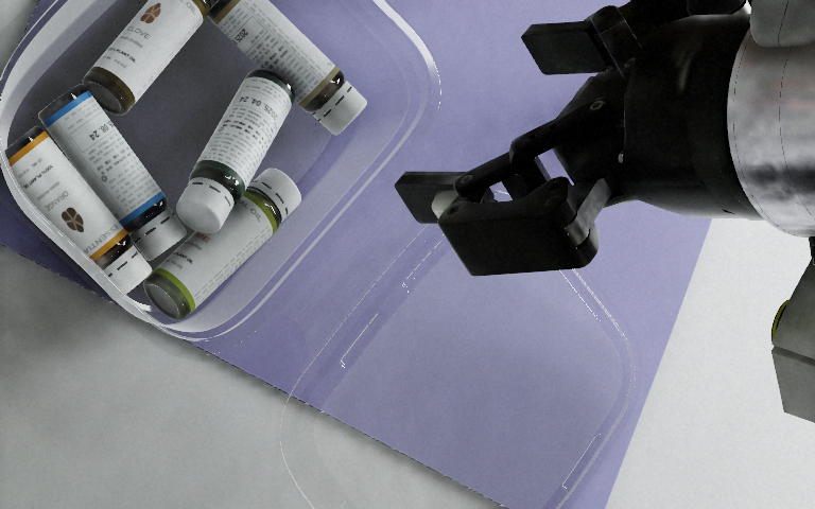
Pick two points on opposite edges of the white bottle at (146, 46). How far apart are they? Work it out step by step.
Real size ≈ 2.4 cm
Opposite edges: (124, 28), (167, 64)
Size in pixels = √((167 - 124)² + (64 - 28)²) = 56 px
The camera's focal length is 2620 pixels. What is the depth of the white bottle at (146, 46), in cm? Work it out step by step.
Depth = focal length × real size / size in pixels = 2620 × 2.4 / 56 = 112.3 cm
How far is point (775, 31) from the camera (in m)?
0.892
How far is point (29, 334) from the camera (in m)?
1.094
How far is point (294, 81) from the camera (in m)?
1.135
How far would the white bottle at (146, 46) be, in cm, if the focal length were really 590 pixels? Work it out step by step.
Depth = focal length × real size / size in pixels = 590 × 2.4 / 56 = 25.3 cm
